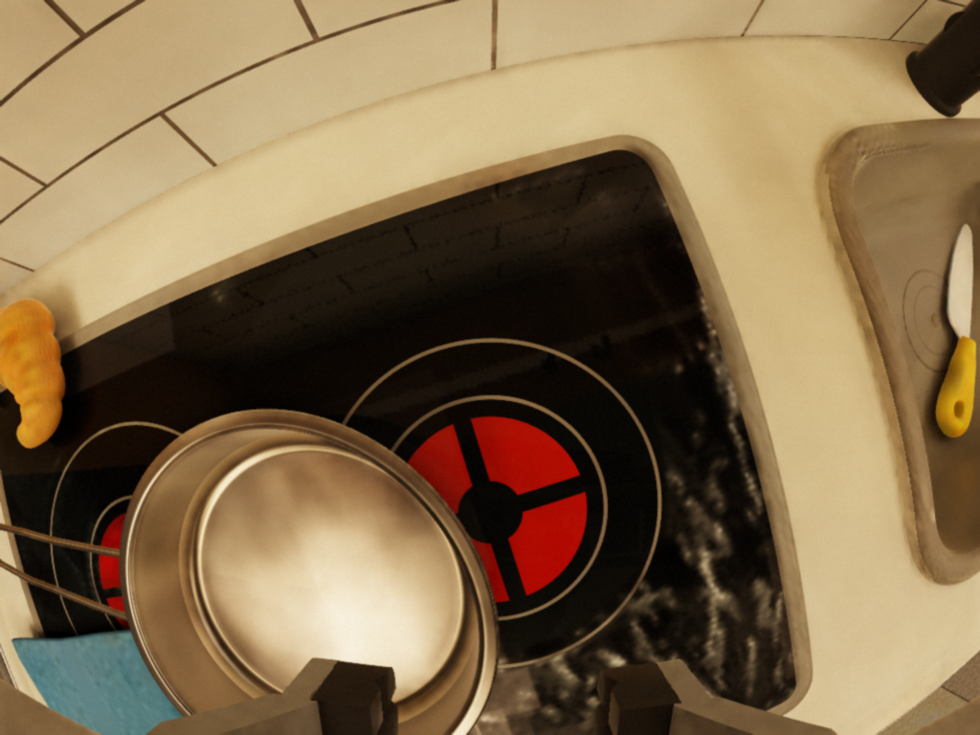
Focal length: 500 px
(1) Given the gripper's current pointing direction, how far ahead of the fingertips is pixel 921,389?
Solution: 11.7cm
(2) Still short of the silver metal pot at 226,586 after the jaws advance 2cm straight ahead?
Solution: yes
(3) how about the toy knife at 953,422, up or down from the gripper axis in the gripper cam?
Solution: up
